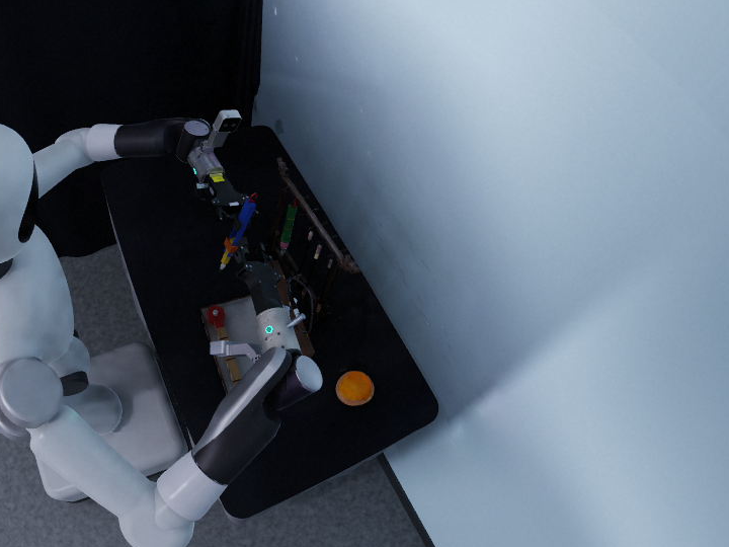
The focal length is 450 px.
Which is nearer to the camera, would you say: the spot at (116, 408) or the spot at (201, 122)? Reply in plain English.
Depth-wise, of the spot at (116, 408) and the spot at (201, 122), the nearer is the spot at (201, 122).
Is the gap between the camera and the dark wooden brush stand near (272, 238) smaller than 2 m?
yes
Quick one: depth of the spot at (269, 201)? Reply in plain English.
The range from the camera to the spot at (269, 201) is 1.43 m.
